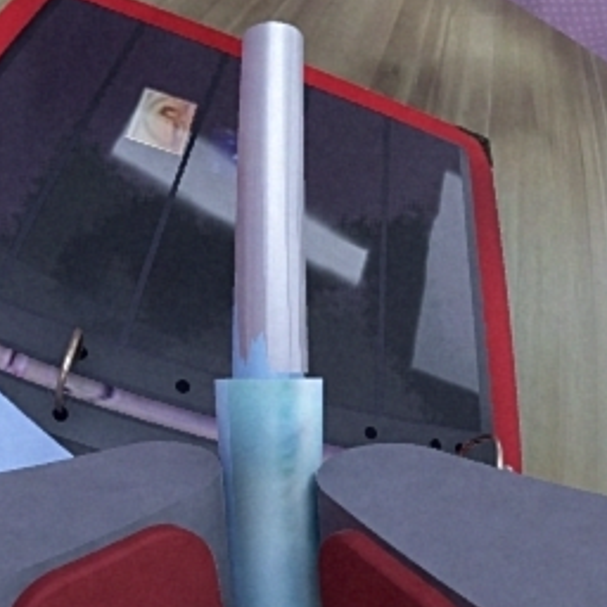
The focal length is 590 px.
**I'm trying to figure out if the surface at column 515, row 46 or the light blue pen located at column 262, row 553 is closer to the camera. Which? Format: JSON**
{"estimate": "light blue pen located at column 262, row 553"}

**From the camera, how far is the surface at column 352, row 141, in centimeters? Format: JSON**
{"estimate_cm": 32.4}

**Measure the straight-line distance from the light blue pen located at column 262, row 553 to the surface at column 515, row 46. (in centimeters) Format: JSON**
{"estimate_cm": 52.3}

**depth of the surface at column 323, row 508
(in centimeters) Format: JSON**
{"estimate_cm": 7.5}

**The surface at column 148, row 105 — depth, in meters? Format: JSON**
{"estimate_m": 0.281}

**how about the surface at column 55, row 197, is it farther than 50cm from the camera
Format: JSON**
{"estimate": false}

